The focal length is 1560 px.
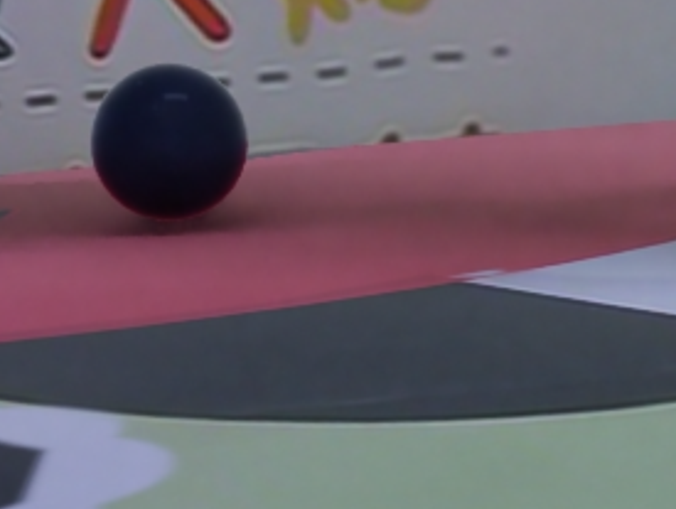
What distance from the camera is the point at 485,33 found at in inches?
21.14

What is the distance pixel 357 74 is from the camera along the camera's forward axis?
0.538 m

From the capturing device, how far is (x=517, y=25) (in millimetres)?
536

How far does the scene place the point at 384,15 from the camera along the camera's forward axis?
536 mm

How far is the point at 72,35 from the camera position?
532mm

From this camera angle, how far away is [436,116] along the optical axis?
21.22 inches

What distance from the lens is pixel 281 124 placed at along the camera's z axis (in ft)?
1.767
